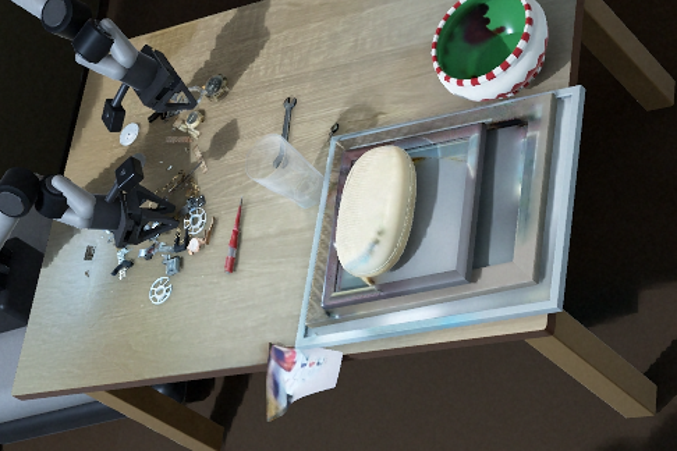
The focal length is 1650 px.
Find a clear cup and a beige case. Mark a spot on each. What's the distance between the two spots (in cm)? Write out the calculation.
Clear cup: at (300, 184), depth ≈ 247.6 cm
Beige case: at (378, 226), depth ≈ 230.7 cm
Gap in the image plane ≈ 12.4 cm
Depth gap = 247.6 − 230.7 = 16.9 cm
Distance = √(gap in the image plane² + depth gap²) = √(12.4² + 16.9²) = 21.0 cm
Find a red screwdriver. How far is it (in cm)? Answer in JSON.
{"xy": [231, 251], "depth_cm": 257.2}
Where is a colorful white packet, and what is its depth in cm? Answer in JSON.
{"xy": [300, 373], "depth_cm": 238.5}
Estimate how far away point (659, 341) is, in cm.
255.7
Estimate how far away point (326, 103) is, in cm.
260.9
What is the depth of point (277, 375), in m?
2.405
